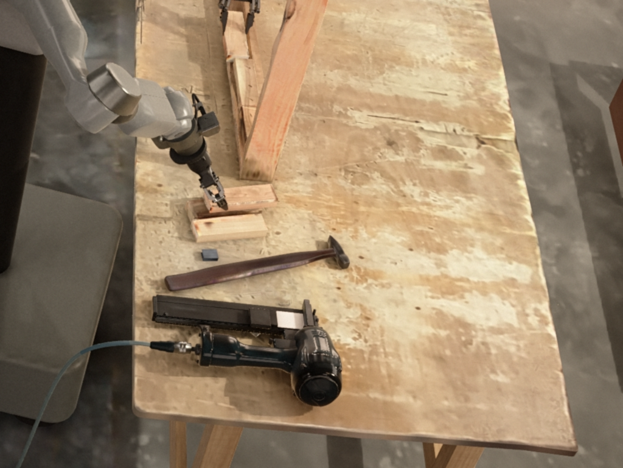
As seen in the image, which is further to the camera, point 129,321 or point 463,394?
point 129,321

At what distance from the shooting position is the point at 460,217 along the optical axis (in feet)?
13.08

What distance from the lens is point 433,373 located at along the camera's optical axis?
11.961 ft

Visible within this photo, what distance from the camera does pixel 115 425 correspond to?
431.8cm

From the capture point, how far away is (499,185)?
4.09 metres

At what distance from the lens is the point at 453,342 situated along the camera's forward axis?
3720mm

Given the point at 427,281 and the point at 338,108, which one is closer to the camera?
the point at 427,281

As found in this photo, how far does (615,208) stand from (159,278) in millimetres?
2081

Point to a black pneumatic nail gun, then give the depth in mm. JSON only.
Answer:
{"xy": [311, 362], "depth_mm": 3455}

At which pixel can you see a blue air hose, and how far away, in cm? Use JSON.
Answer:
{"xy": [143, 343], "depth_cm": 345.6}

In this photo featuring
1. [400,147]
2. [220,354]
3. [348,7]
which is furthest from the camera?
[348,7]

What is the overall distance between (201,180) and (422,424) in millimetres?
674

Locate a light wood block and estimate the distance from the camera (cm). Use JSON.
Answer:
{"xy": [218, 232], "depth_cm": 373.6}

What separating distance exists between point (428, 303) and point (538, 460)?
0.96 metres

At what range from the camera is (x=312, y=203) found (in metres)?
3.90

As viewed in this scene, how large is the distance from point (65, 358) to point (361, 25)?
109.2 centimetres

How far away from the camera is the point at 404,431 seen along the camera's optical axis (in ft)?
11.56

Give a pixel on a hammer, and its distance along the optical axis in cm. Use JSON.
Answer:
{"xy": [224, 274], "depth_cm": 366.2}

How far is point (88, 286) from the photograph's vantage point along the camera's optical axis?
4.25m

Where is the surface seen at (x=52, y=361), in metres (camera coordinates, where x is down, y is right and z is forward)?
(0.292, -0.595, 4.068)

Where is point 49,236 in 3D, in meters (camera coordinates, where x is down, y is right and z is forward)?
(0.005, -0.639, 4.329)
